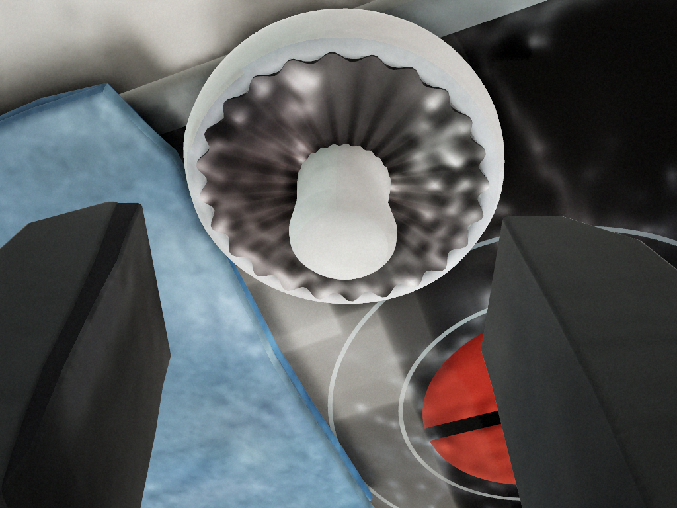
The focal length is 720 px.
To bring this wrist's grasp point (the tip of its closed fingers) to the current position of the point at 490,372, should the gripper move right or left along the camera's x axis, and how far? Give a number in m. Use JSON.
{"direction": "right", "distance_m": 0.018}

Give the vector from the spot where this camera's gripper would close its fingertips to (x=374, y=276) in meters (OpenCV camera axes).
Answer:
(0.007, -0.002, 0.033)

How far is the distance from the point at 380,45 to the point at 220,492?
10.8 centimetres

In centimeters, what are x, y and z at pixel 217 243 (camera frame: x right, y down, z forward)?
(-1.9, -0.2, 10.9)

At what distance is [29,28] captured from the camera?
0.370 ft

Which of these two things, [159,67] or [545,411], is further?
[159,67]

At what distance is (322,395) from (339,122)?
73mm

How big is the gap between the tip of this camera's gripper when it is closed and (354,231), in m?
0.011

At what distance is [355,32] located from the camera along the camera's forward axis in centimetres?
9.1

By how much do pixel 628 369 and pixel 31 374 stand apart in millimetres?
42

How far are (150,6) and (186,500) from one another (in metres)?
0.105

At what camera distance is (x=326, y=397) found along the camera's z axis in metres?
0.152

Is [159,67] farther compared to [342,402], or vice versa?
[342,402]

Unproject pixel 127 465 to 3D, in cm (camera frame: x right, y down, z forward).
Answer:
(-1.9, 1.9, 6.5)

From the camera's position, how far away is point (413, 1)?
10.5 cm

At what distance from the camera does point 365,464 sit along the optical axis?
0.164 metres

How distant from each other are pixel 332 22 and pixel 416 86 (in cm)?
1.4

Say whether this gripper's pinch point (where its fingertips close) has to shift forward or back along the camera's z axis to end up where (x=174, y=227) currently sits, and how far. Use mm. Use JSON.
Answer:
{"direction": "forward", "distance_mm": 40}

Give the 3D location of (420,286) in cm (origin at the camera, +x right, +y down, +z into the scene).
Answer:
(1.3, 0.5, 11.3)

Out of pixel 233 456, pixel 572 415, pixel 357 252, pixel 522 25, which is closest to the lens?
pixel 572 415

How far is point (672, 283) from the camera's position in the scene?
2.40 inches

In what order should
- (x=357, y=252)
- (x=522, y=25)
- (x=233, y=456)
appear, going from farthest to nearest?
(x=233, y=456), (x=522, y=25), (x=357, y=252)

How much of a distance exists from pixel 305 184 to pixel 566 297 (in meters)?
0.044

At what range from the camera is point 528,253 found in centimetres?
6.7

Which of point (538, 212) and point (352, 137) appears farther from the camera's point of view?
point (538, 212)

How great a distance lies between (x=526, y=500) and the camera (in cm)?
6.8

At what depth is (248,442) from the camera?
148 mm
